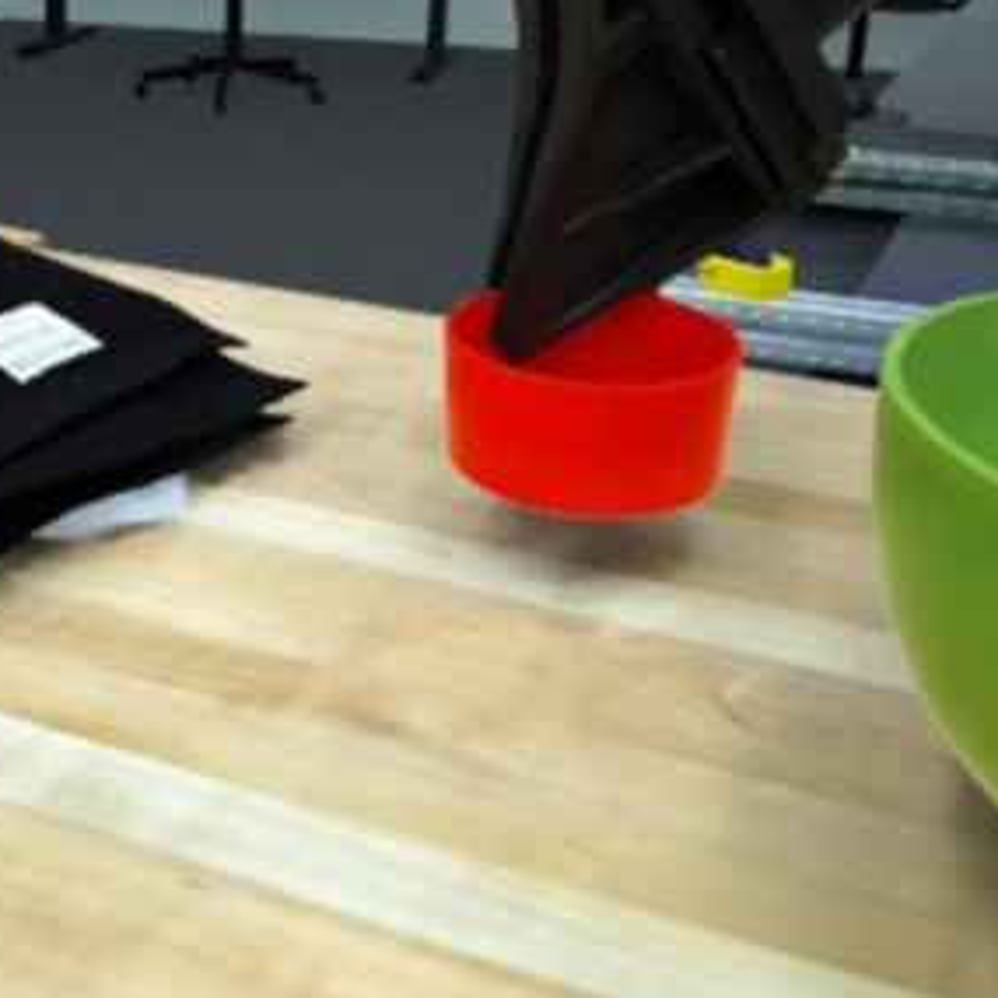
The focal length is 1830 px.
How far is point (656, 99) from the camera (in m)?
0.468
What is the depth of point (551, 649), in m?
0.418
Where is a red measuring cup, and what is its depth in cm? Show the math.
Location: (660, 407)
Edge pixels: (444, 392), (735, 392)
Size in the image = 735 - 444 = 291 px
True size: about 7.0 cm
Depth = focal length * true size / size in the image = 1830 * 7.0 / 291 = 44.0 cm
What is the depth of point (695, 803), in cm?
35.8
